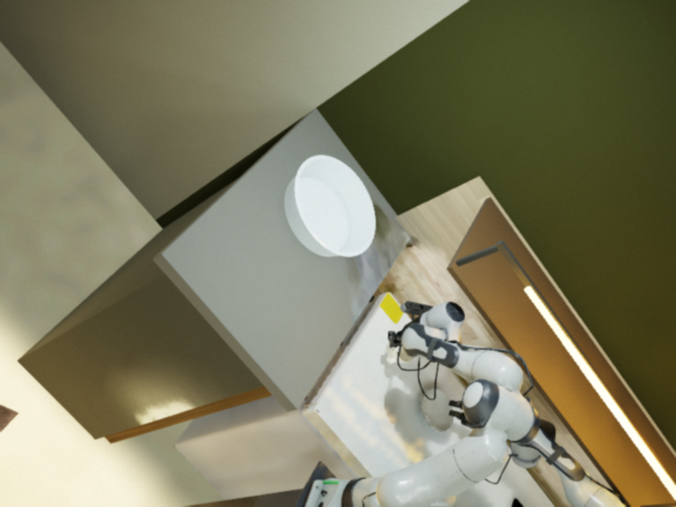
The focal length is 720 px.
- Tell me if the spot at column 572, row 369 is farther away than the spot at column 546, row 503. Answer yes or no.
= no
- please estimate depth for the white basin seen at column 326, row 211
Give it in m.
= 2.25
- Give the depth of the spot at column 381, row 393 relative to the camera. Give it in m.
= 2.45
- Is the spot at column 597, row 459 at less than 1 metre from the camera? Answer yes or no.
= no
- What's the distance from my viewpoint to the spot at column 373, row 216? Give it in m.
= 2.24
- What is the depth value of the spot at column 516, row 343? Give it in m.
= 2.11
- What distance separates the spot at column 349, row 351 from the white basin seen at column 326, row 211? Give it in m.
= 0.49
